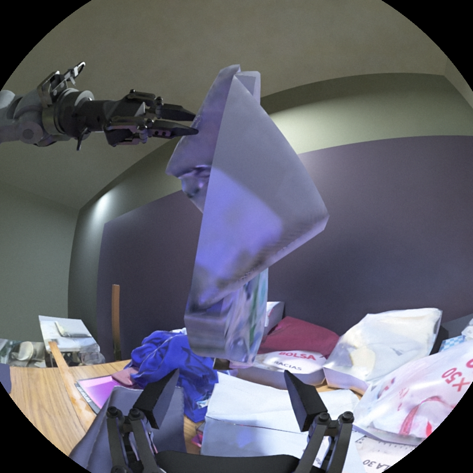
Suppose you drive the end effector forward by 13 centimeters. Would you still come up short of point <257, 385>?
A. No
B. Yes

B

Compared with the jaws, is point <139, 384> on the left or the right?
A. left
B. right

A

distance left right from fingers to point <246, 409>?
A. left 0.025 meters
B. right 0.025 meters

B

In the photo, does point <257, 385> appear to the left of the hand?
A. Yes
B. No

B

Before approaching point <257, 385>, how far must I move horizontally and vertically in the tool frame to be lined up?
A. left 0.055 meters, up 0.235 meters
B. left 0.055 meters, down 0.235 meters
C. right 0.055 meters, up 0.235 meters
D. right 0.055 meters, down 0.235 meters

D

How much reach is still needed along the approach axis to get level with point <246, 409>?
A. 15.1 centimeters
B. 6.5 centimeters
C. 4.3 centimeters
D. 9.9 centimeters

A

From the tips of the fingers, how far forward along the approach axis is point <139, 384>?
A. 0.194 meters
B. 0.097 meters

A

